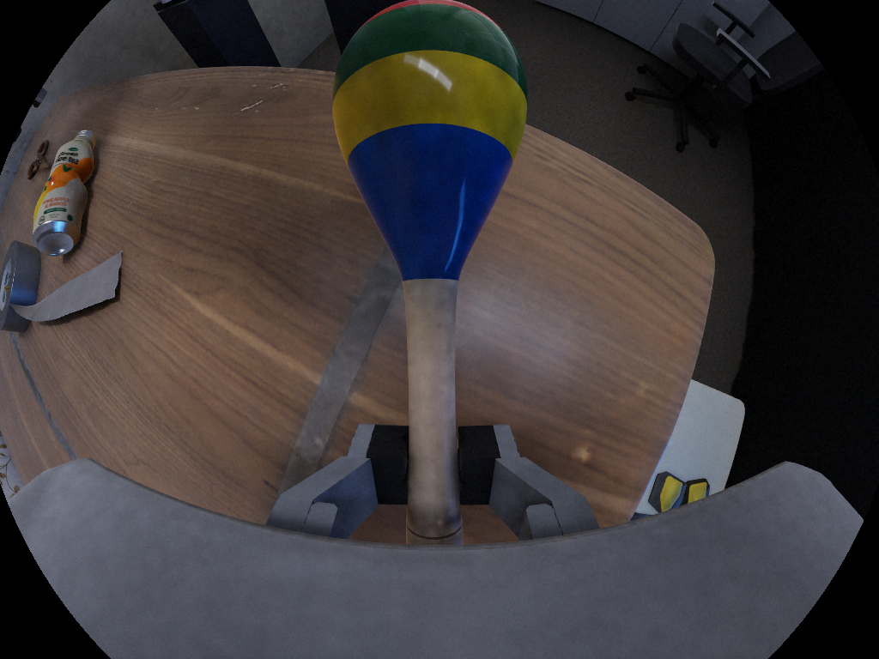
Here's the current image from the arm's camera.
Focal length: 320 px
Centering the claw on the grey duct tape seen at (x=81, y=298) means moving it 34.8 cm to the left and 3.7 cm up.
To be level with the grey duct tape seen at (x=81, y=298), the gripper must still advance 9.3 cm.
